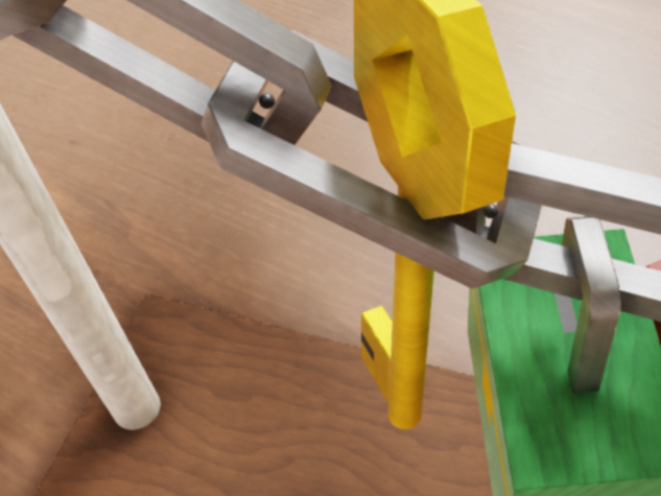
what's the real distance the key @ x=430, y=139 to the spot at x=9, y=278 22.6 cm
How much more depth does the spot at x=141, y=442 have than the key @ x=430, y=139? 13.2 cm
Guess how far the green box @ x=626, y=477 is from the lens. 15.5 cm
Which sits in front relative to the camera, the spot at x=109, y=491 or the spot at x=9, y=278? The spot at x=109, y=491
Depth to the spot at x=302, y=374, please. 28.2 cm
Let me know the depth of the spot at x=494, y=454. 18.0 cm
From the camera, how far is the spot at x=634, y=10? 37.8 cm
